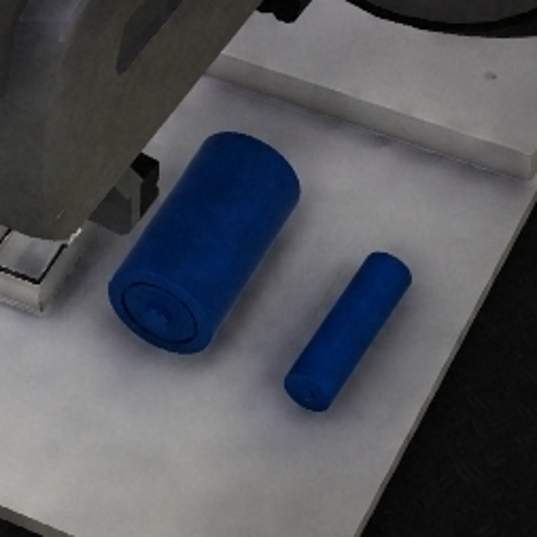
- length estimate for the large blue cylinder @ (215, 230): 66 millimetres
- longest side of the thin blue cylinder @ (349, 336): 51 millimetres
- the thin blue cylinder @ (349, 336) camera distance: 657 millimetres
